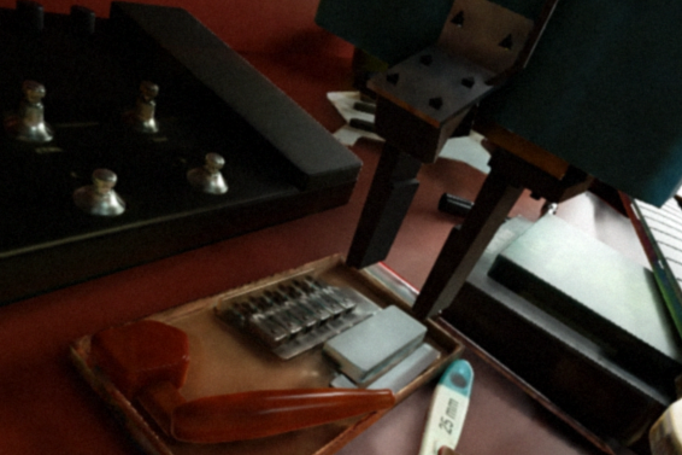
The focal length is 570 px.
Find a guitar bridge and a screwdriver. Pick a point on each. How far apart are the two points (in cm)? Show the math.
Guitar bridge: pixel (300, 318), depth ≈ 26.9 cm
Screwdriver: pixel (587, 435), depth ≈ 28.3 cm
Offset across the image ≈ 15.3 cm
Depth offset = 28.3 − 26.9 = 1.4 cm
Straight-line distance = √(offset across the image² + depth offset²) = √(15.3² + 1.4²) = 15.4 cm
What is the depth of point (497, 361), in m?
0.30
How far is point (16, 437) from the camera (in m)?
0.18
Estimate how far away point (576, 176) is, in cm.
19.5
